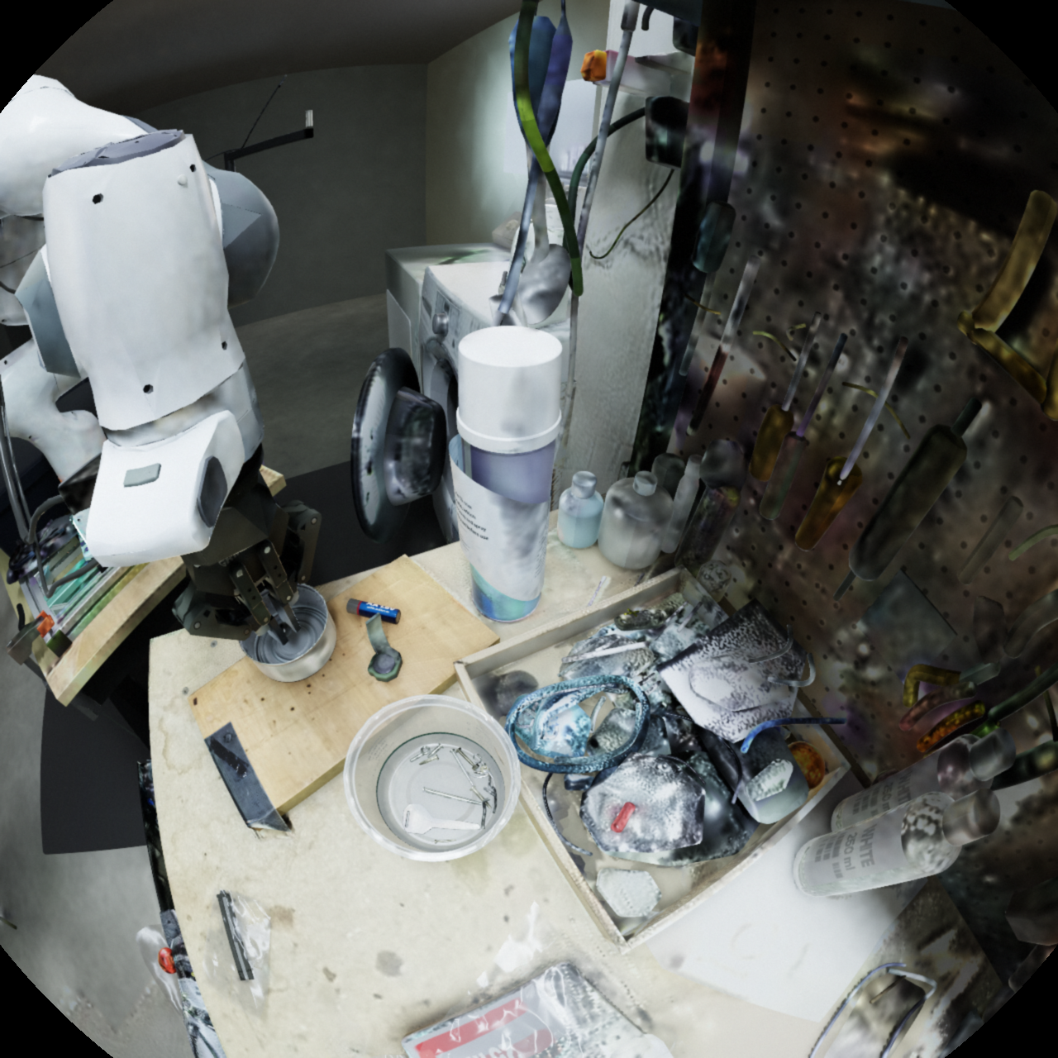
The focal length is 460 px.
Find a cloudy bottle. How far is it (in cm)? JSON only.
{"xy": [651, 508], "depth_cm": 43.1}
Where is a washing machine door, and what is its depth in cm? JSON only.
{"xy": [392, 478], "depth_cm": 109.7}
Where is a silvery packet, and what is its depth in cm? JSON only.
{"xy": [735, 661], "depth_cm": 34.8}
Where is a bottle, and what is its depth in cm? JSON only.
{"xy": [921, 847], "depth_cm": 14.7}
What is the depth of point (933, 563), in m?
0.24
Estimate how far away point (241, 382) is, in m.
0.19
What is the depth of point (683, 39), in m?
0.21
